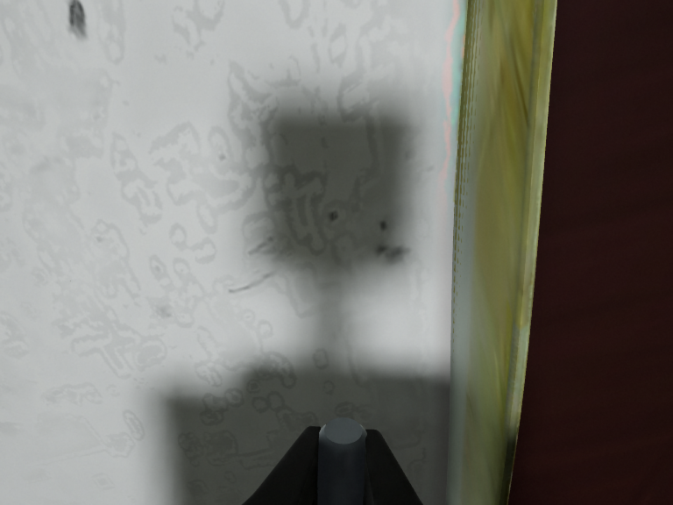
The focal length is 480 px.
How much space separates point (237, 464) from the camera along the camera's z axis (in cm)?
14.7

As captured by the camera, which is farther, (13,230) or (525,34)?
(13,230)

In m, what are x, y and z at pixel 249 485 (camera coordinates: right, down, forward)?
(-0.027, 0.073, 0.149)

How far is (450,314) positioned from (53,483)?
13.5 centimetres

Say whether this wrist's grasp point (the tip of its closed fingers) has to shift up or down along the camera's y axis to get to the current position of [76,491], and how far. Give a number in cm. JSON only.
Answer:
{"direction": "down", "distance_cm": 3.1}

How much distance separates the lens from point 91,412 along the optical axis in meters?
0.142

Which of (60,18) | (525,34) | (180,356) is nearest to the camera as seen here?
(525,34)

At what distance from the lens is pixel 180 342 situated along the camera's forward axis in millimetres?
134

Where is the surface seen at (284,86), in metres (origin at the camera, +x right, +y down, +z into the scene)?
(-0.012, -0.039, 0.112)

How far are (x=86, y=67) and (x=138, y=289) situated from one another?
0.056 m

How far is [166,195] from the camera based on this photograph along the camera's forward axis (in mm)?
121

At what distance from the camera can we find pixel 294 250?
0.124m

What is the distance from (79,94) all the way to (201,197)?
37mm

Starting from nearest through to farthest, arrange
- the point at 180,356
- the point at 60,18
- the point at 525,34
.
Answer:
1. the point at 525,34
2. the point at 60,18
3. the point at 180,356

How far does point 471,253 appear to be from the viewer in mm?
109

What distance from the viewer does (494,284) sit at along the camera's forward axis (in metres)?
0.098

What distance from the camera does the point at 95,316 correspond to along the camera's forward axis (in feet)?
0.433

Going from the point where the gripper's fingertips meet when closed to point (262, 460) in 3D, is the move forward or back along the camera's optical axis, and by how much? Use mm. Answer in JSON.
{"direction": "forward", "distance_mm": 37}

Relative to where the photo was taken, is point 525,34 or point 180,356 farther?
point 180,356

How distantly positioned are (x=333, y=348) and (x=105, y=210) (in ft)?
0.230

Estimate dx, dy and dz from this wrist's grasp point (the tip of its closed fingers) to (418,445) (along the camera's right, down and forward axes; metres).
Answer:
(0.023, 0.013, 0.034)

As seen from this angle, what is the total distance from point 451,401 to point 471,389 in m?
0.020

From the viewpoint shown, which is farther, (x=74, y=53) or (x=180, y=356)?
(x=180, y=356)

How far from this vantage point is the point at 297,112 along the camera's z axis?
0.372ft

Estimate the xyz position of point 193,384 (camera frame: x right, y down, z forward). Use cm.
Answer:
(-4.1, 3.8, 13.8)

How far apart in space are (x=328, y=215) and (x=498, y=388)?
0.185 ft

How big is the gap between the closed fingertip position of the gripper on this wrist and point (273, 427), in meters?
0.039
